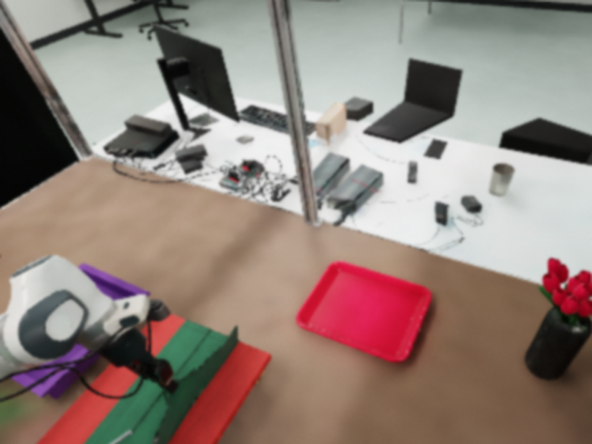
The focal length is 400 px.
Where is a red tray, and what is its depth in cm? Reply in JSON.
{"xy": [358, 304], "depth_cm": 118.6}
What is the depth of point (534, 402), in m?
0.967
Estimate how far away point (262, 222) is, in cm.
146.6
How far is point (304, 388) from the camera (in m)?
1.016
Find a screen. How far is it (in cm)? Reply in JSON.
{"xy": [181, 51], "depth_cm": 182.0}
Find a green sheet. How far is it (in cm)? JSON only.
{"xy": [133, 422], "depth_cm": 88.9}
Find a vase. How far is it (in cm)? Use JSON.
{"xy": [569, 326], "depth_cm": 86.5}
